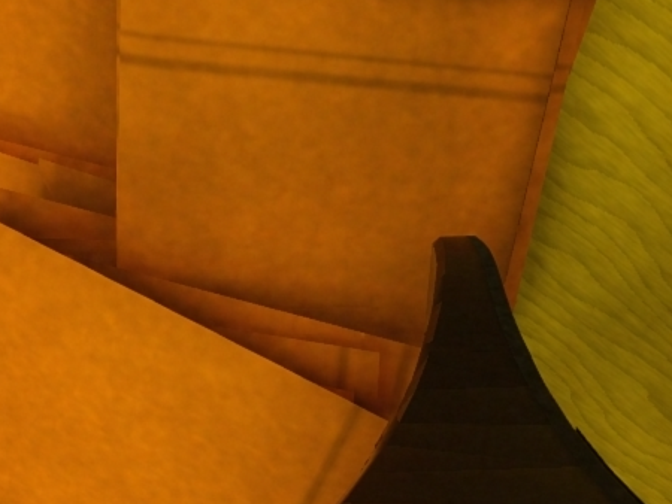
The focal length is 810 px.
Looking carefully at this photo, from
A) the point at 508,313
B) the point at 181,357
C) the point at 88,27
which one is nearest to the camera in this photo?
the point at 508,313

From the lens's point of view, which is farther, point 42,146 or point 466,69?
point 42,146

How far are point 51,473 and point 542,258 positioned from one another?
0.376 feet

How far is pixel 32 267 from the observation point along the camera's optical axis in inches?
5.61

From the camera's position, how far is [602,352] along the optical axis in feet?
0.62

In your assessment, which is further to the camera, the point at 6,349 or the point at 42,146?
the point at 42,146

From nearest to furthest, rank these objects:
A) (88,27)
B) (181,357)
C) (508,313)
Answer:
1. (508,313)
2. (181,357)
3. (88,27)

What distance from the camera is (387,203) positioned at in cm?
15.5

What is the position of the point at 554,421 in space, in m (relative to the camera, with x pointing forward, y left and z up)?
(0.070, -0.019, -0.015)

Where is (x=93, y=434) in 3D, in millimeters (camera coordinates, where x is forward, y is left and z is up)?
(154, 47, -35)

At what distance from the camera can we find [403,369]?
14.4cm

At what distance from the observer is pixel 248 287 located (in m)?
0.16

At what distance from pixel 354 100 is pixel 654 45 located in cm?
6.1

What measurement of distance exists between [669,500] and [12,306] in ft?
0.54

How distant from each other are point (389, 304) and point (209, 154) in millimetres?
48

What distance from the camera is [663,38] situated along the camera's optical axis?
0.16m

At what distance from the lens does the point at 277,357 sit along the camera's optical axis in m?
0.15

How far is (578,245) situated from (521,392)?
0.11m

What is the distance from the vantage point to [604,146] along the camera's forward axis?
0.17 m

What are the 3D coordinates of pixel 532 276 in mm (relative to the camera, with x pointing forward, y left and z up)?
(184, -45, -6)

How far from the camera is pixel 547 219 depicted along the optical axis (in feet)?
0.58

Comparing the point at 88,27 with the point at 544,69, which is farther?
the point at 88,27

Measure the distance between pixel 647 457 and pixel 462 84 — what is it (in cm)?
11.2
